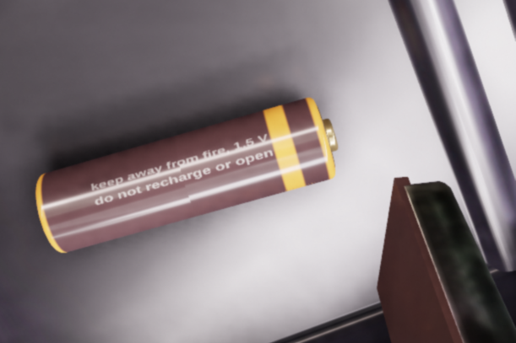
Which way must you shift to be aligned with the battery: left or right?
Right.
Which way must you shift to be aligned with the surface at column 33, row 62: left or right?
Left.
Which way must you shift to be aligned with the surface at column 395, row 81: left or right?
Right.
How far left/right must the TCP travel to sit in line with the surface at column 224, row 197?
0.9 cm to the right.
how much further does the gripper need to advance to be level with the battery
Around 1.2 cm.
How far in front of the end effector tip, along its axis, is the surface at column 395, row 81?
Around 2.6 cm.
